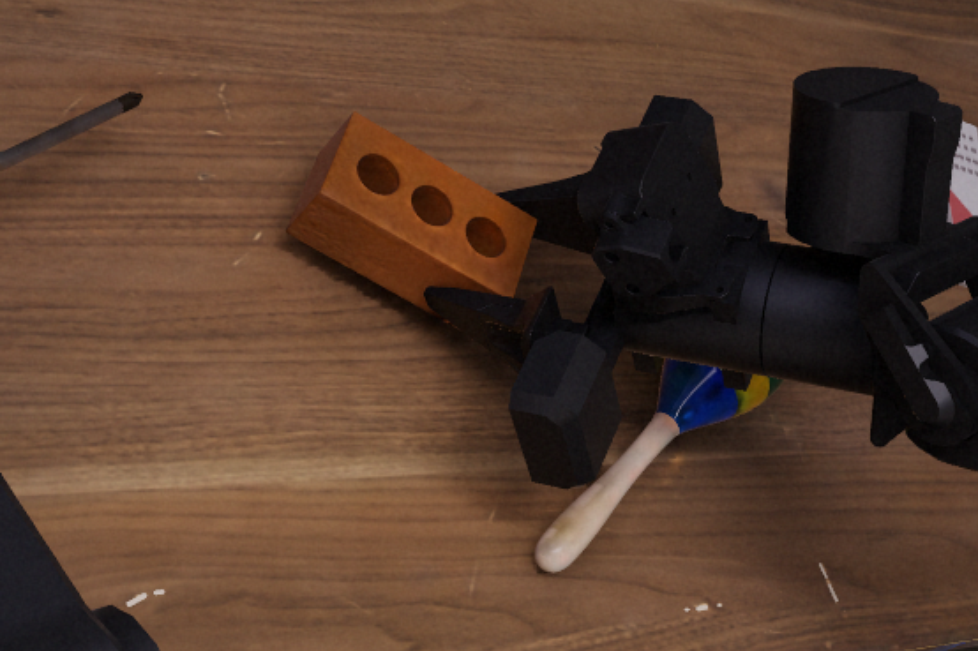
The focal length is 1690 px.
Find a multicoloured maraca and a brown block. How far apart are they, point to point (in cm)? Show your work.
Multicoloured maraca: at (678, 403), depth ≈ 81.0 cm
Brown block: at (415, 242), depth ≈ 73.5 cm
Offset in the image plane ≈ 14.0 cm
Depth offset = 81.0 − 73.5 = 7.5 cm
Distance = √(offset in the image plane² + depth offset²) = √(14.0² + 7.5²) = 15.9 cm
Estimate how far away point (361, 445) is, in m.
0.743
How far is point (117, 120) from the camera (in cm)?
74.5
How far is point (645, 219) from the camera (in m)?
0.661
